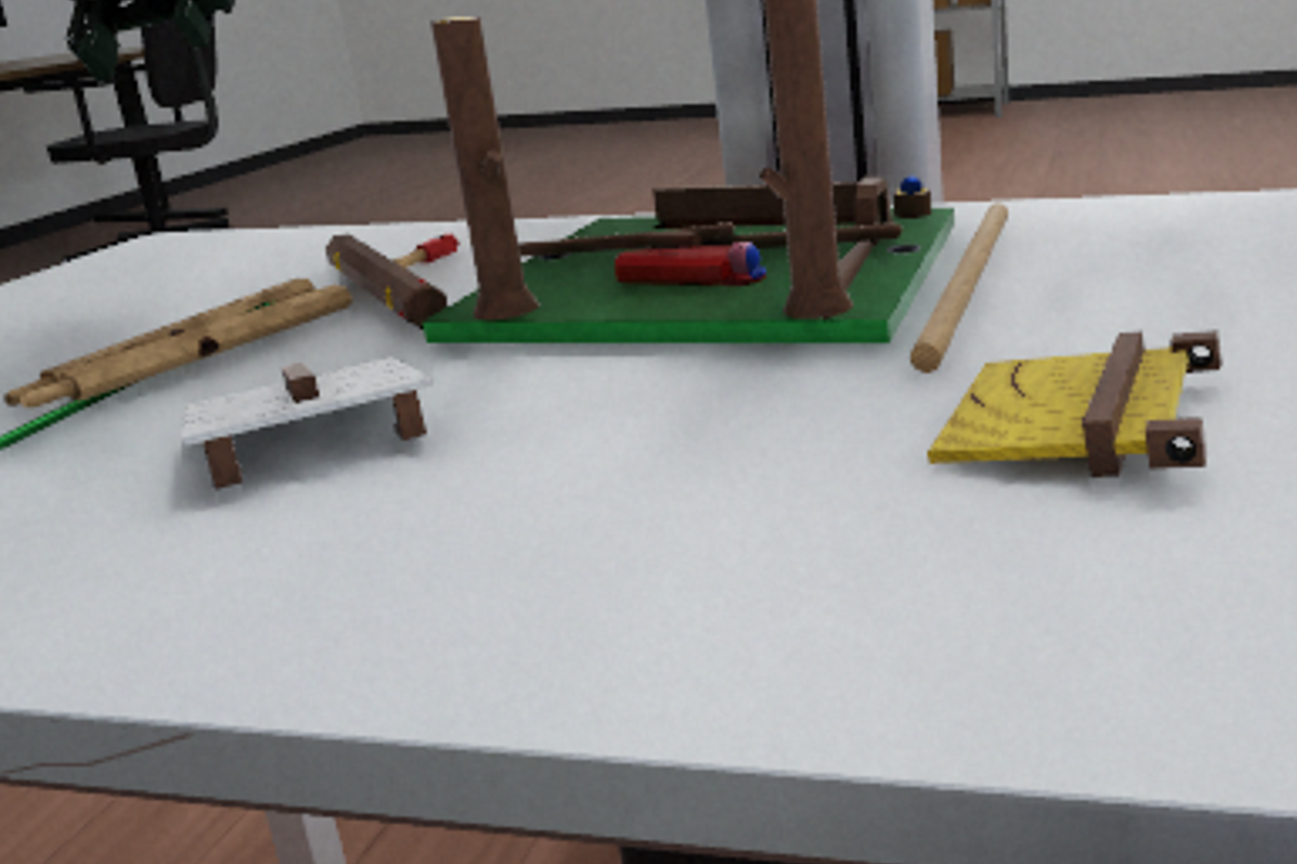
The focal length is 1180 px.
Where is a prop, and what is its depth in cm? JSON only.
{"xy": [606, 240], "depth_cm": 70.7}
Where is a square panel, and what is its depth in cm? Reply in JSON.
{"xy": [216, 418], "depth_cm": 49.4}
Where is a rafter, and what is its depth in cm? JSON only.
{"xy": [193, 351], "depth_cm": 62.1}
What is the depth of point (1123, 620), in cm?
33.1
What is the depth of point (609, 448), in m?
0.48
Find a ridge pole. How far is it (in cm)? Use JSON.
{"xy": [966, 277], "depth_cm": 61.4}
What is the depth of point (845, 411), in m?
0.49
